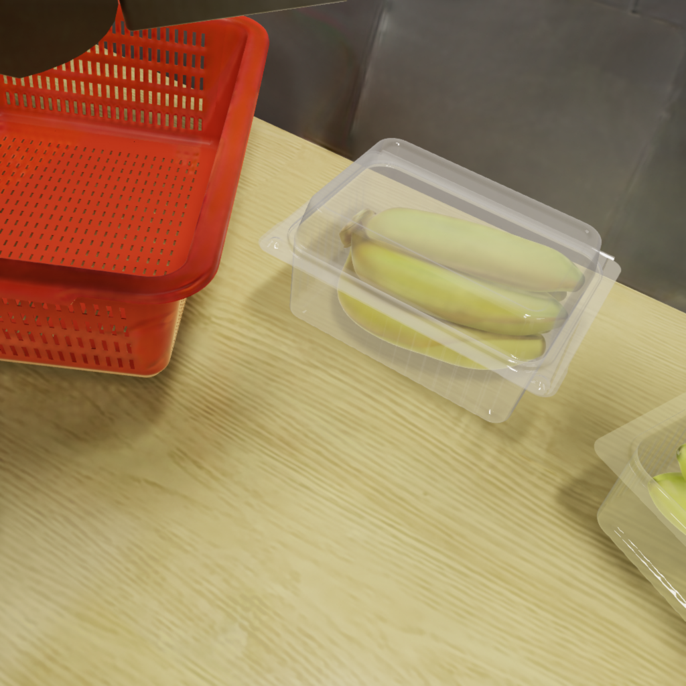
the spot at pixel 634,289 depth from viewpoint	639 mm.
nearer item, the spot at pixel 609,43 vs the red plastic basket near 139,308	The red plastic basket near 139,308.
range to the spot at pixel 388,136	672 mm.
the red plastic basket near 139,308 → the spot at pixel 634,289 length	422 mm.
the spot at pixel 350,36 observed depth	641 mm.
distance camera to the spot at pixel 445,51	609 mm.
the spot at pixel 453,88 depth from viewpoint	622 mm.
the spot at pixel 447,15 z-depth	593 mm.
